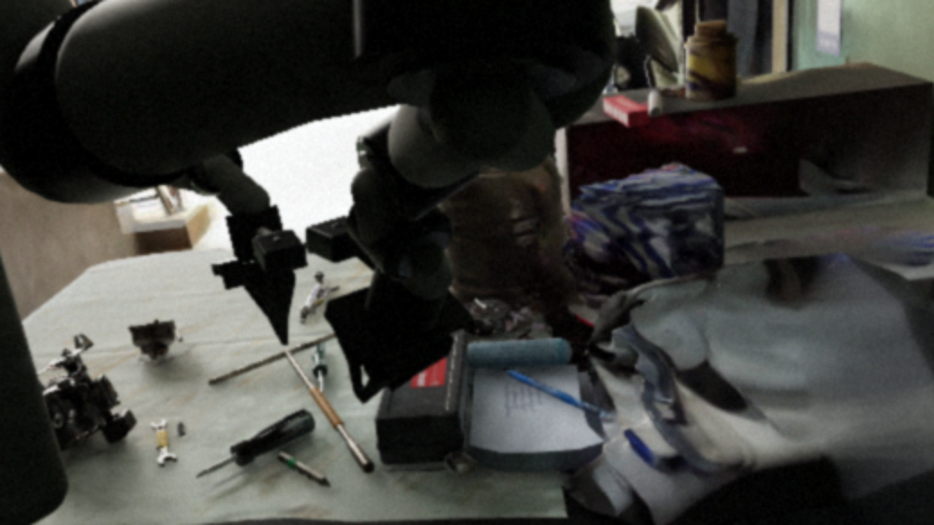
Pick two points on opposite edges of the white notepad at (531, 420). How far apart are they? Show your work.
Actual span ≈ 10.6 cm
Edges: (471, 420), (586, 420)
Apparent span = 586 - 471 = 115 px
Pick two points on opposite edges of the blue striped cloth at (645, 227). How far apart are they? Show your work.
Actual span ≈ 18.8 cm
Edges: (563, 258), (723, 199)
Apparent span = √((723 - 563)² + (258 - 199)²) = 171 px
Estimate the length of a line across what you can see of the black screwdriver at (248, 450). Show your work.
Actual span ≈ 13.0 cm
Edges: (197, 478), (313, 416)
Apparent span = √((313 - 197)² + (478 - 416)²) = 132 px
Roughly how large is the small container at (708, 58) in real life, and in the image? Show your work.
Actual span ≈ 10.4 cm
Edges: (711, 20), (711, 102)
Apparent span = 102 - 20 = 82 px
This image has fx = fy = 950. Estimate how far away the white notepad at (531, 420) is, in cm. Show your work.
Distance = focal length × actual span / apparent span = 950 × 10.6 / 115 = 87.6 cm
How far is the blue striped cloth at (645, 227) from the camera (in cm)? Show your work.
Distance = focal length × actual span / apparent span = 950 × 18.8 / 171 = 104.4 cm
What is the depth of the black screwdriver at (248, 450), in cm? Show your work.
Distance = focal length × actual span / apparent span = 950 × 13.0 / 132 = 93.6 cm
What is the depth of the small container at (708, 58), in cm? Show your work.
Distance = focal length × actual span / apparent span = 950 × 10.4 / 82 = 120.5 cm
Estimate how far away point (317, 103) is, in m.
0.347
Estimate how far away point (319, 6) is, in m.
0.318
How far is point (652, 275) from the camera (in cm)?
96.8
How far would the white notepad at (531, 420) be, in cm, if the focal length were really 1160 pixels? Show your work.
Distance = focal length × actual span / apparent span = 1160 × 10.6 / 115 = 106.9 cm
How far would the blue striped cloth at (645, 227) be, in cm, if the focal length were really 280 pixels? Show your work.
Distance = focal length × actual span / apparent span = 280 × 18.8 / 171 = 30.8 cm
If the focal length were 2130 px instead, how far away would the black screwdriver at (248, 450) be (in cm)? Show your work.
Distance = focal length × actual span / apparent span = 2130 × 13.0 / 132 = 209.8 cm
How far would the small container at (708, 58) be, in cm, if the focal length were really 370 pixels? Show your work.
Distance = focal length × actual span / apparent span = 370 × 10.4 / 82 = 46.9 cm
